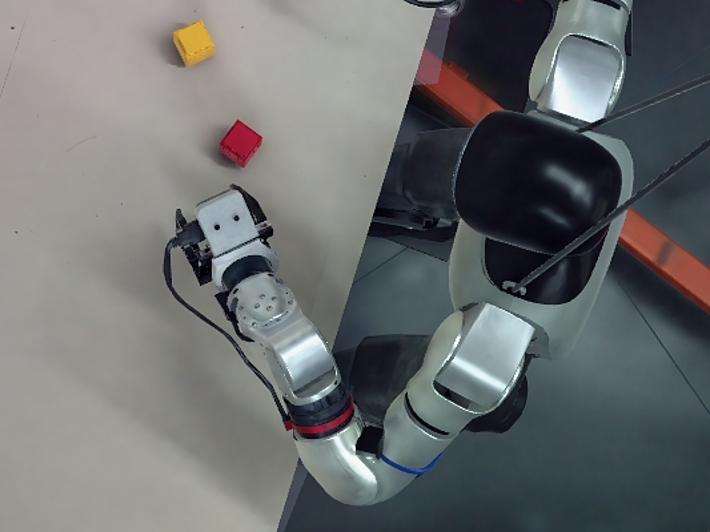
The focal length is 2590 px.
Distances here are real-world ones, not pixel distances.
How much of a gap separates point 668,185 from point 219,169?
101.8 centimetres

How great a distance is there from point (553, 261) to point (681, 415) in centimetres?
131.8

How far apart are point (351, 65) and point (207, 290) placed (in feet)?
0.913

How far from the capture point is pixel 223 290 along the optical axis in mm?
2527

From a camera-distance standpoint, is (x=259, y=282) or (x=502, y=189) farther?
(x=259, y=282)

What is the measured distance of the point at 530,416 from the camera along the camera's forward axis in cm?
345.0

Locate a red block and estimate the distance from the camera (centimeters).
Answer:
[240, 149], 261.7 centimeters

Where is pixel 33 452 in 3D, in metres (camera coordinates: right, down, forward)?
(-0.323, 0.188, 2.606)

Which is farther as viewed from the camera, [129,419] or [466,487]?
[466,487]

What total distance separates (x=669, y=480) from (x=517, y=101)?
54.7 cm

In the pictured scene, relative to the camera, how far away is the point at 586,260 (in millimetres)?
2353

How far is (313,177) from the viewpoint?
8.734 ft

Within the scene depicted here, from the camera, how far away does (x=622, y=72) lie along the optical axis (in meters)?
2.413

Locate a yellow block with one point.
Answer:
(192,39)

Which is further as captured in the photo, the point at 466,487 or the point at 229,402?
the point at 466,487

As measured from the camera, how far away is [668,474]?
11.324 feet

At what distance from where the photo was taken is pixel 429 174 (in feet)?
9.407

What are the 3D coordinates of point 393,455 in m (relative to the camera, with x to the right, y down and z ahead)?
(0.037, 0.180, 2.452)

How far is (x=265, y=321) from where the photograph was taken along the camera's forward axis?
2.452 meters
